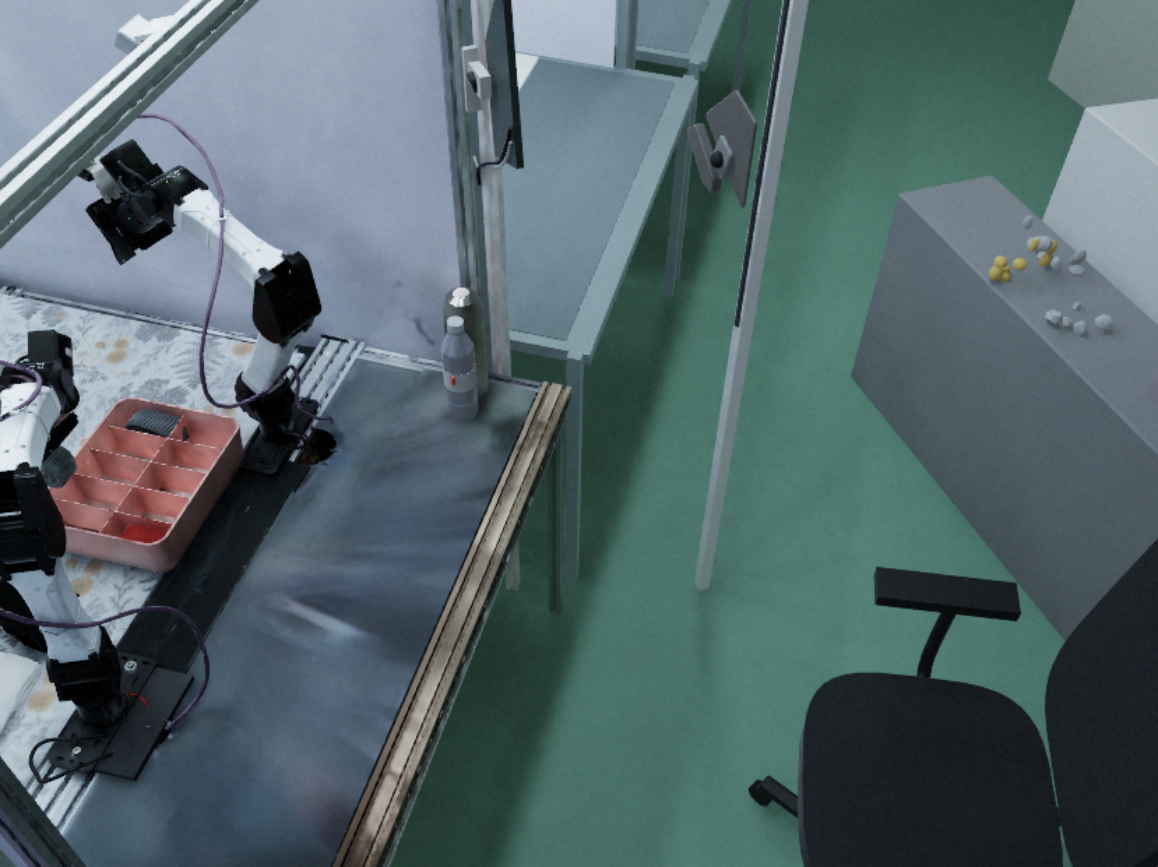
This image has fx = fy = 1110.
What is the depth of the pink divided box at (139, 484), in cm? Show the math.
Real size ≈ 32.0 cm
Edges: (93, 556), (189, 407)
Size in the image = √((189 - 93)² + (556 - 407)²) = 177 px
Distance from the camera = focal length × real size / size in the image = 1110 × 32.0 / 177 = 200.7 cm
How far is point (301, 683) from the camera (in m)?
1.75
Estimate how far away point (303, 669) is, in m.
1.77
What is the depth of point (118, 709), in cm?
166.6
